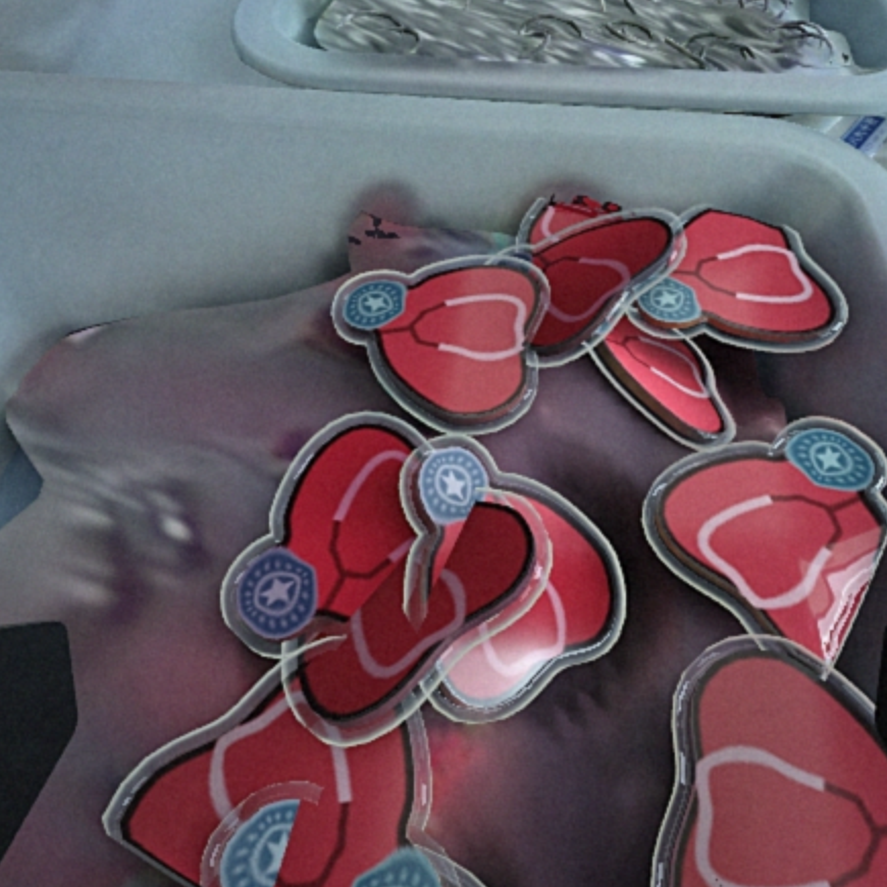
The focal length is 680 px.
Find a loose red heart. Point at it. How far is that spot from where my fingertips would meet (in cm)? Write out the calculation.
Where the fingertips would meet: at (475, 674), depth ≈ 8.3 cm
Loose red heart: at (282, 588), depth ≈ 13.2 cm
Forward = object depth - fingertip depth = 13.2 - 8.3 = 4.9 cm
Right of the fingertips ≈ -3.9 cm
Down from the fingertips ≈ 0.1 cm
Straight-line distance = √(forward² + right² + down²) = √(4.9² + (-3.9)² + 0.1²) = 6.3 cm
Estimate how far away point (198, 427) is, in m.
0.19
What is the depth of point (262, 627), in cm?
12.8
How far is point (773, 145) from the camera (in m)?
0.20
